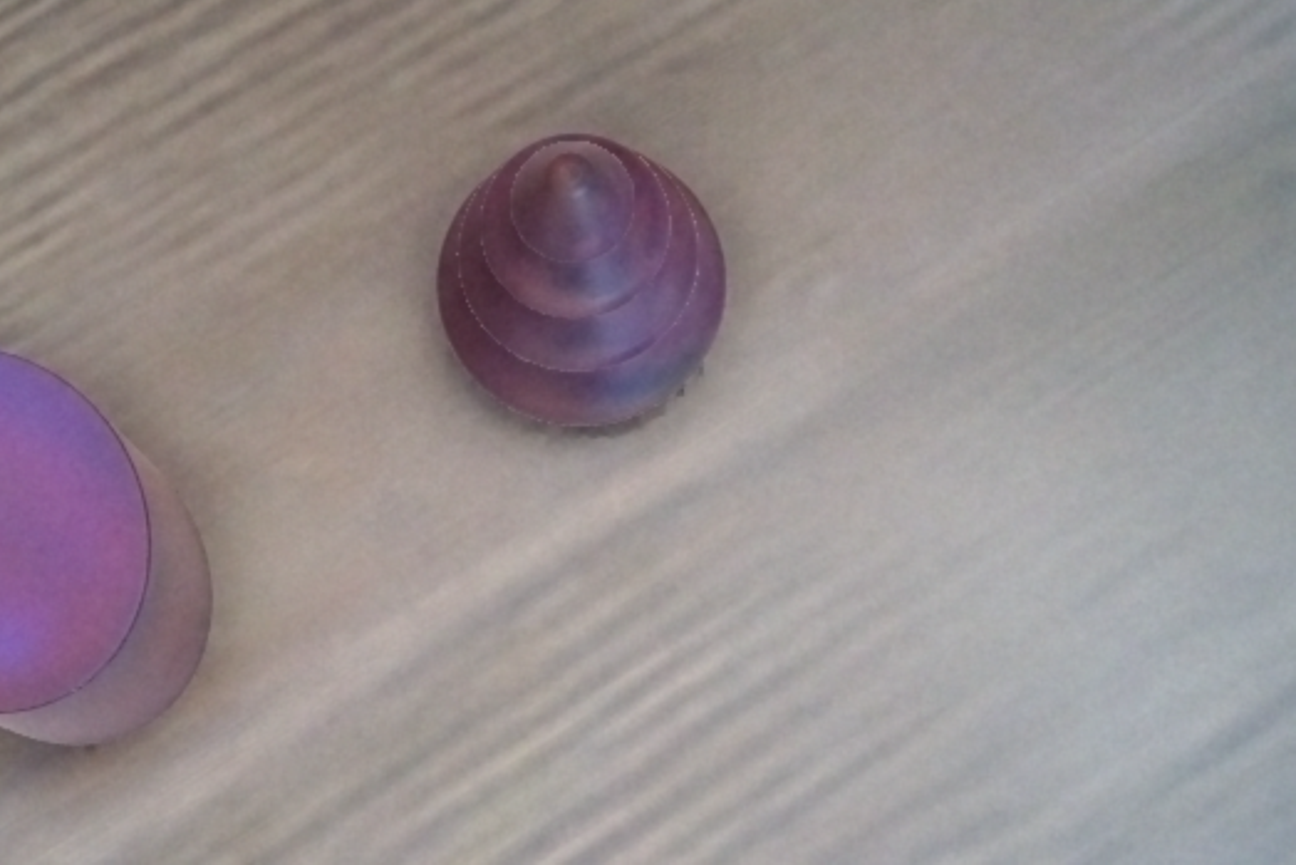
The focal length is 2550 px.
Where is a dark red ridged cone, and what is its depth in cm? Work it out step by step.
Pixel: (551, 325)
Opposite edges: (453, 220), (710, 348)
Size in the image = sqrt((710 - 453)^2 + (348 - 220)^2) = 287 px
True size ≈ 3.5 cm
Distance from the camera = focal length * true size / size in the image = 2550 * 3.5 / 287 = 31.1 cm
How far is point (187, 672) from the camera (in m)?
0.302
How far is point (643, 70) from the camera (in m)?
0.319
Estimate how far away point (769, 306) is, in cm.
31.2
